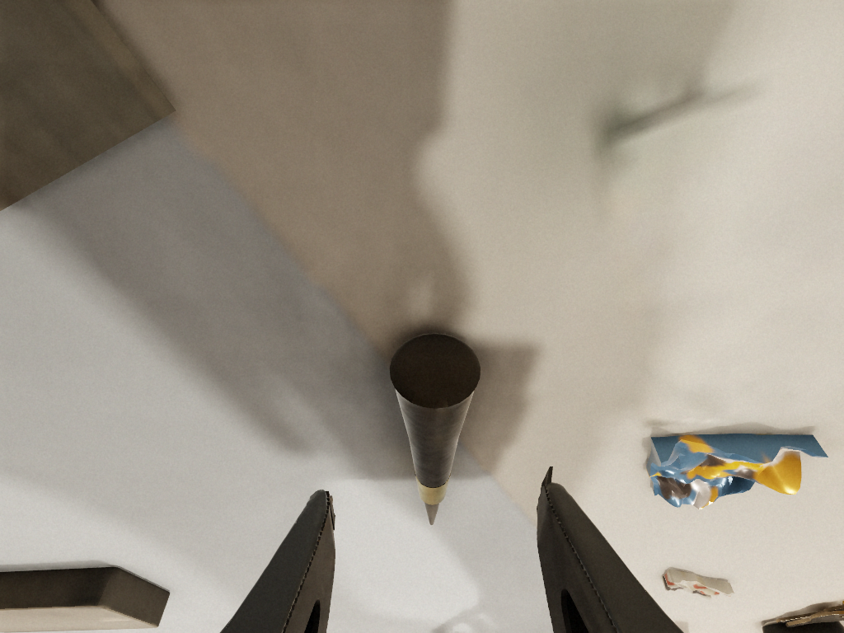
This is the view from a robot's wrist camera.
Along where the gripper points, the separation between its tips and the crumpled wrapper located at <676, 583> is 4.8 cm.
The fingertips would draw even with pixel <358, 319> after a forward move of 1.7 cm.
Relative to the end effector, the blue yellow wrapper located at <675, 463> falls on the right.
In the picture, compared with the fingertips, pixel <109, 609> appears lower.
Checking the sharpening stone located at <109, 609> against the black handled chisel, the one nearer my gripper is the black handled chisel.
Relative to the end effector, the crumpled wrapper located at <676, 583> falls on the right.
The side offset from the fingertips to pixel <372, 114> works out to 1.1 cm left.
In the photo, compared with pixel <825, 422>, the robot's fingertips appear lower.
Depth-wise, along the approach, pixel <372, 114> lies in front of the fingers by 0.8 cm.
